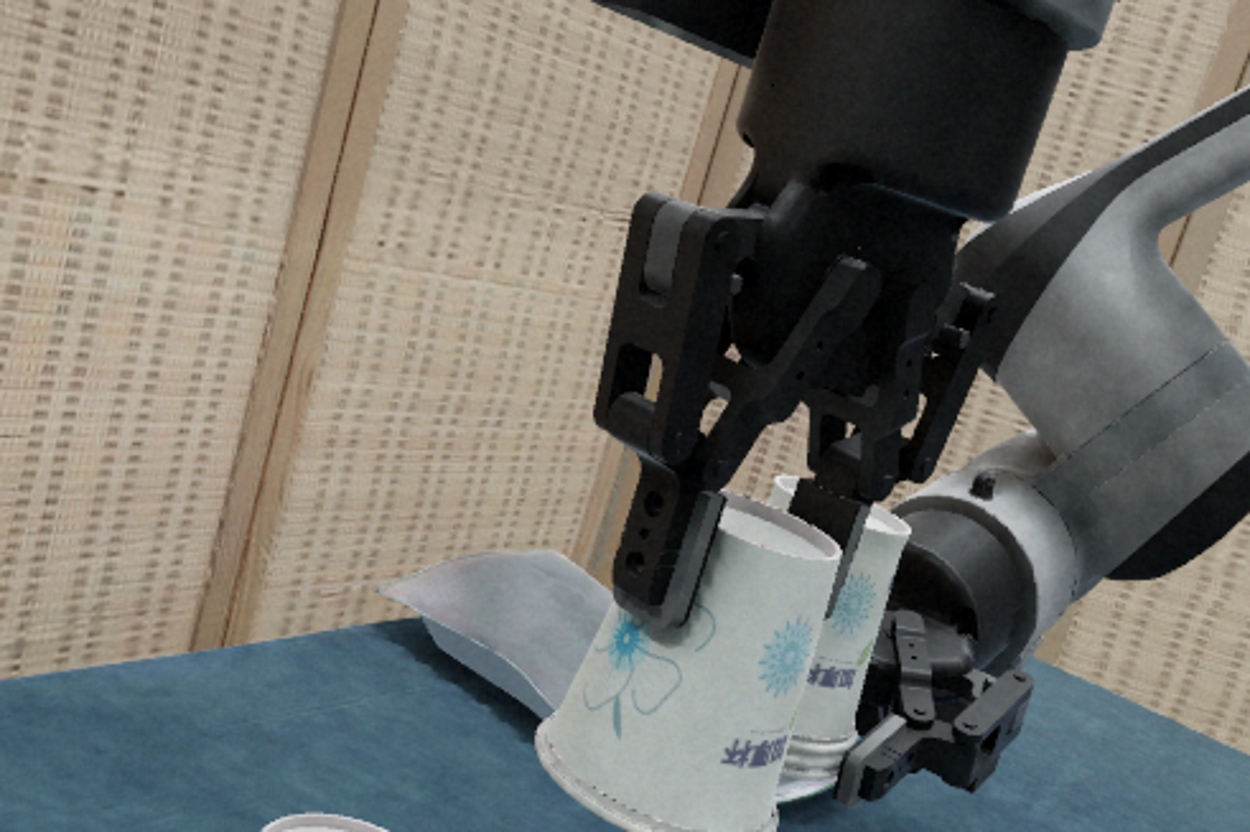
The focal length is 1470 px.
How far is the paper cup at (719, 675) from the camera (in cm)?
40.0
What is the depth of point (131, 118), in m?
1.01
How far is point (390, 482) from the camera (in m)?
1.36
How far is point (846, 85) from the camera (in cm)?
34.4
